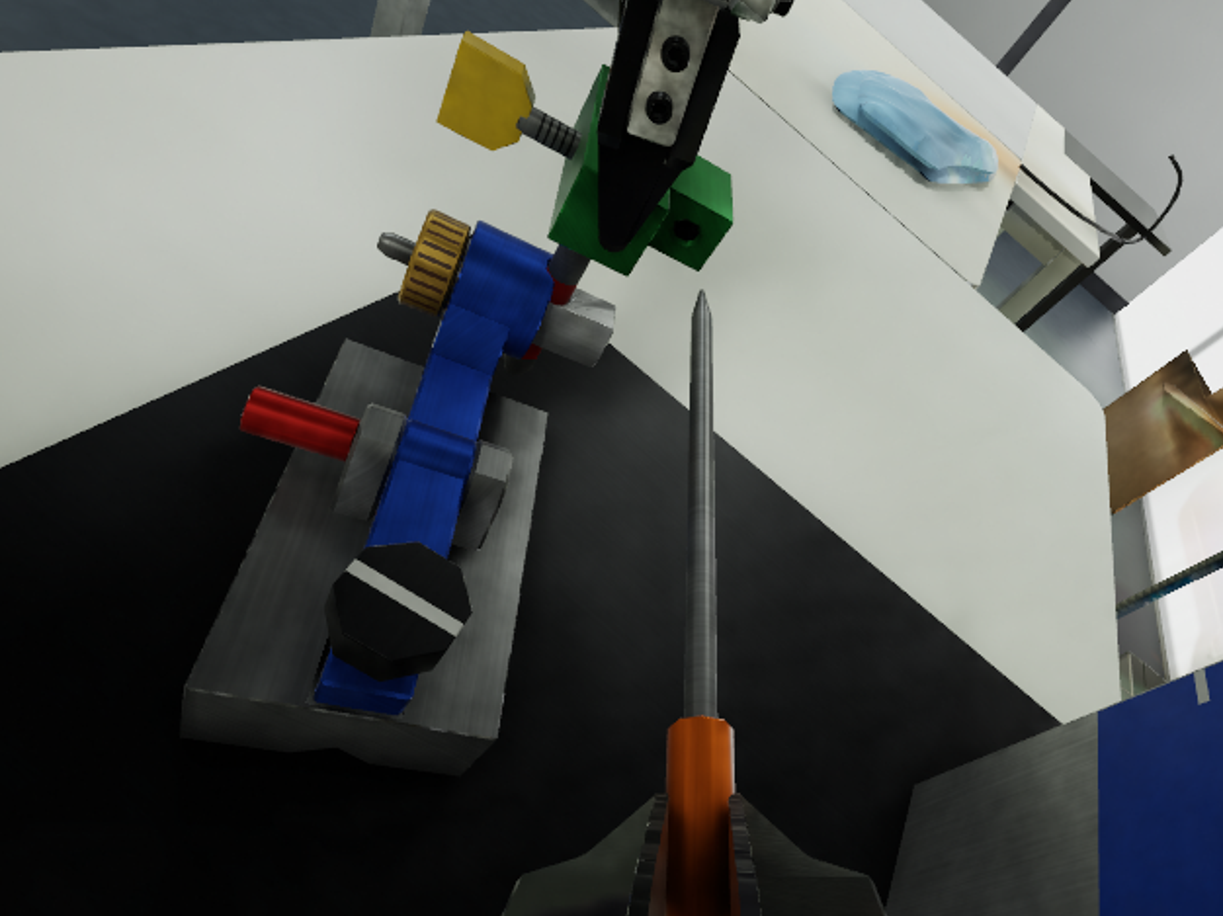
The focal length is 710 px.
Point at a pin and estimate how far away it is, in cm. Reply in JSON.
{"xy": [297, 415], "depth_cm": 17.1}
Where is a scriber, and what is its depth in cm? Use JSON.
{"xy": [706, 909], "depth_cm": 8.6}
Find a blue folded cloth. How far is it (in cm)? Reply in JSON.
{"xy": [948, 143], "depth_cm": 91.3}
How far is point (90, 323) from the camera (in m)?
0.228
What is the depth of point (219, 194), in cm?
28.6
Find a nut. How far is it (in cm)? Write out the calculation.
Location: (438, 274)
Endpoints: (416, 310), (451, 216)
Apparent size = √((451 - 416)² + (310 - 216)²) = 100 px
True size ≈ 2.8 cm
Depth = focal length · true size / apparent size = 710 · 2.8 / 100 = 19.9 cm
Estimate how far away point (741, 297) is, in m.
0.464
